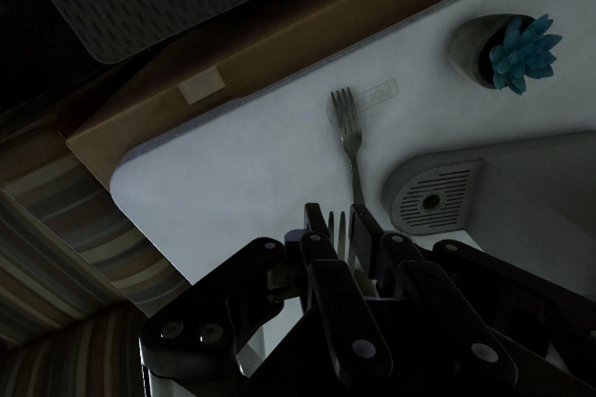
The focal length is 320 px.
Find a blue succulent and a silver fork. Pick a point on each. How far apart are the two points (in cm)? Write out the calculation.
Blue succulent: at (512, 54), depth ~ 24.3 cm
Silver fork: at (351, 142), depth ~ 33.3 cm
Offset across the image ~ 12.0 cm
Depth offset = 33.3 - 24.3 = 9.0 cm
Distance = sqrt(offset across the image**2 + depth offset**2) = sqrt(12.0**2 + 9.0**2) = 15.0 cm
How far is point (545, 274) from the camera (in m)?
0.29
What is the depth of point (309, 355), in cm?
7.4
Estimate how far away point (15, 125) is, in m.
0.56
